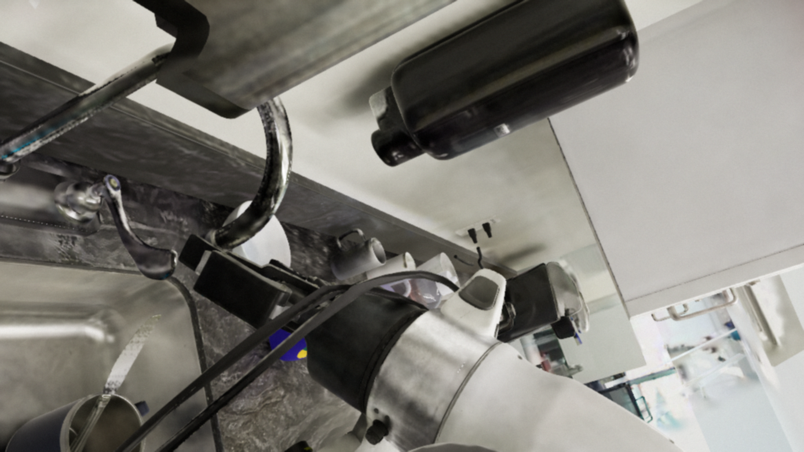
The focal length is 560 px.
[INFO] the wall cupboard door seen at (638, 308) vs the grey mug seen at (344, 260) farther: The grey mug
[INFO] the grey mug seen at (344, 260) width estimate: 3.9 inches
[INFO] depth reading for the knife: 22.3 inches
